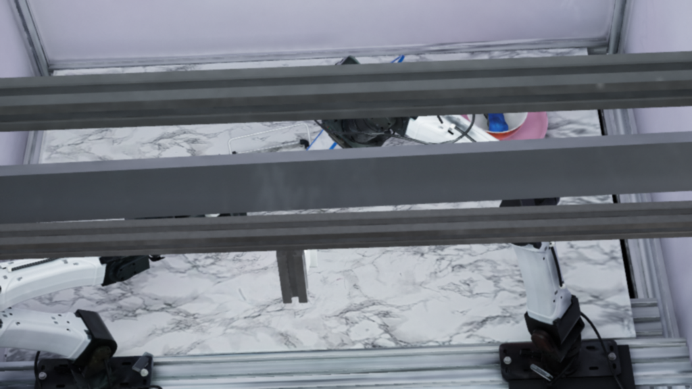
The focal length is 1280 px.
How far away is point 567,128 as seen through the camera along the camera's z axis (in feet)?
8.25

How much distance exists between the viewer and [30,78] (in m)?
1.29

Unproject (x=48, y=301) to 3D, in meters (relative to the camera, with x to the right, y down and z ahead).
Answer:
(-0.539, 0.194, 2.328)

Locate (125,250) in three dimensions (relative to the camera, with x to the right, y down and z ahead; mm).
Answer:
(-247, 62, 1433)

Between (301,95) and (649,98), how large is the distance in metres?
0.34

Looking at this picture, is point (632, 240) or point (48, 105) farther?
point (632, 240)

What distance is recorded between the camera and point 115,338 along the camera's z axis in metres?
2.27

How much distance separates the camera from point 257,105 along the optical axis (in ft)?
4.22

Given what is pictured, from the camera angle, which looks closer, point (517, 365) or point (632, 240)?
point (517, 365)

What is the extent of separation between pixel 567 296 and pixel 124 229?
0.87m

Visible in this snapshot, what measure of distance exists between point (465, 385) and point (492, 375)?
0.05m

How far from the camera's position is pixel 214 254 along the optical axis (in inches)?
93.33

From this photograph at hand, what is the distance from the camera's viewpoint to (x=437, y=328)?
2.25m

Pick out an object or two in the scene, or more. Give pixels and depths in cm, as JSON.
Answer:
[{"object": "whiteboard stand", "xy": [303, 142], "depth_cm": 251.6}]

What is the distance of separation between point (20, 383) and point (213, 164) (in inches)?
37.49

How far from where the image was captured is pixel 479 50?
105.17 inches

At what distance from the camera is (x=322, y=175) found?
4.788 feet

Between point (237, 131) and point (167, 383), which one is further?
point (237, 131)
